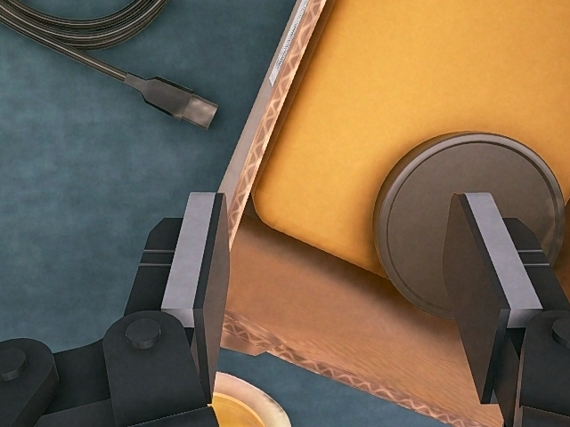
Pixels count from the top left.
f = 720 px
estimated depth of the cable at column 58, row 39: 0.305m.
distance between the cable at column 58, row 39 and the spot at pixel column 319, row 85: 0.119m.
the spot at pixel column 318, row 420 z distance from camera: 0.365m.
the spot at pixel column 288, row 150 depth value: 0.267m.
